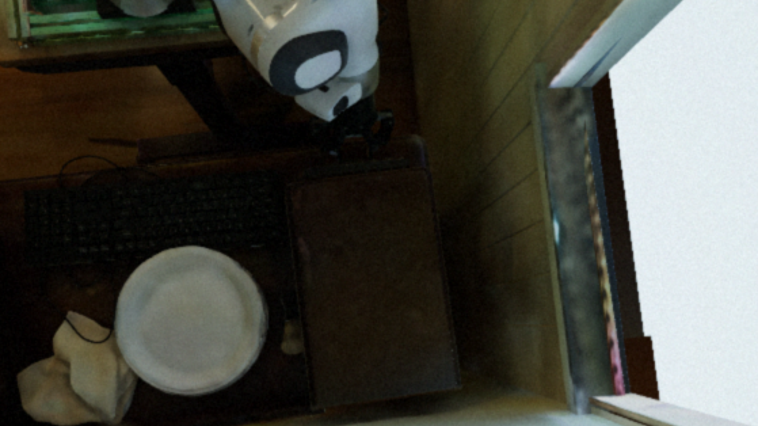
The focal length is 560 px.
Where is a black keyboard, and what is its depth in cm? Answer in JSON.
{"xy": [56, 224], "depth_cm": 98.4}
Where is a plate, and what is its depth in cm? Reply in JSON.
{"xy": [191, 289], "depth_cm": 99.1}
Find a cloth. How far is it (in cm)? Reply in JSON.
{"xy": [46, 387], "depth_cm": 94.7}
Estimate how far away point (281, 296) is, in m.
0.99
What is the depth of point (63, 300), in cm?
100.2
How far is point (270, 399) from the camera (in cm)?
101.2
